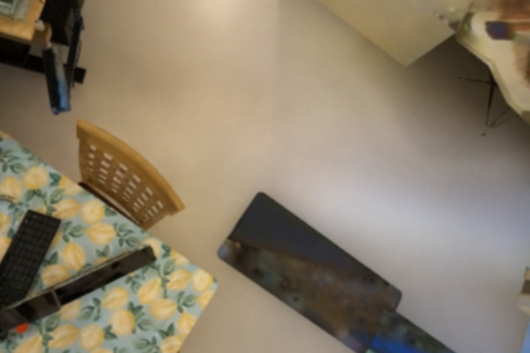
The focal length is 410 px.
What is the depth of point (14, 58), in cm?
203.9
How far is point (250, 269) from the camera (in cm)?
224.1
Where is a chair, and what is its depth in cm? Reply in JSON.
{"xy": [96, 139], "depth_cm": 128.8}
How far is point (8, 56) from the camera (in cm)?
203.3
